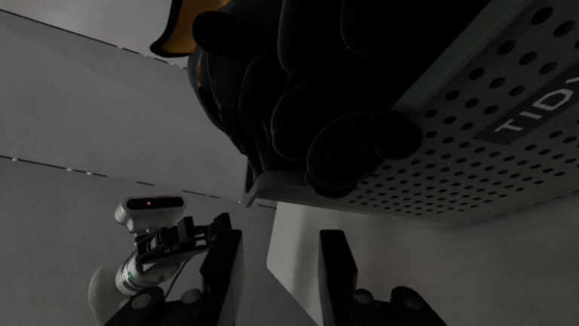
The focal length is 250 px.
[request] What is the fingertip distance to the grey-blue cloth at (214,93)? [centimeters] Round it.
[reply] 11 cm.
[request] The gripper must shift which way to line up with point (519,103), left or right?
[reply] Right.
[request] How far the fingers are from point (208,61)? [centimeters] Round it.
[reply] 13 cm.
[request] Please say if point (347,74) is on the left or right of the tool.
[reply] Right.
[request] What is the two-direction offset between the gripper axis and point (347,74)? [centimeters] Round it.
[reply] Right: 3 cm; up: 6 cm.
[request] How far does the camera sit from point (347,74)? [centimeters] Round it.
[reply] 11 cm.
